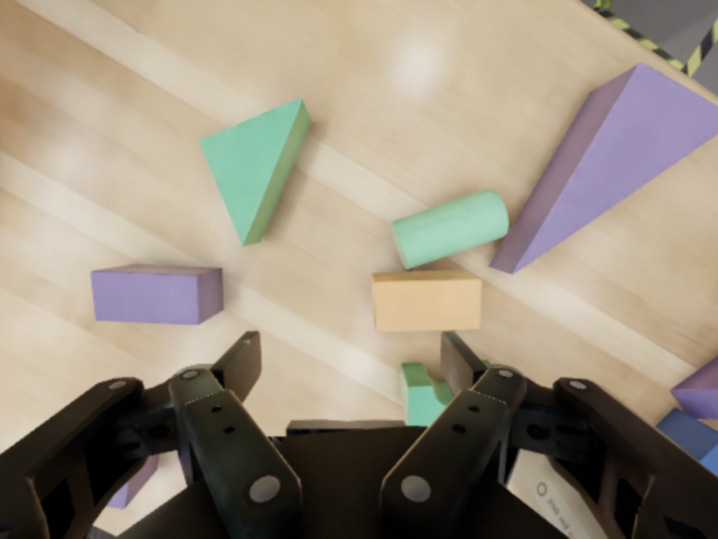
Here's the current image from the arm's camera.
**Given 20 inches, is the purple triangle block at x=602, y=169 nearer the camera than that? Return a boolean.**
True

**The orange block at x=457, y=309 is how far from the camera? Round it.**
I'd estimate 8 inches.

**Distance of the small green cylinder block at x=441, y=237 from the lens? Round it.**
Around 8 inches.

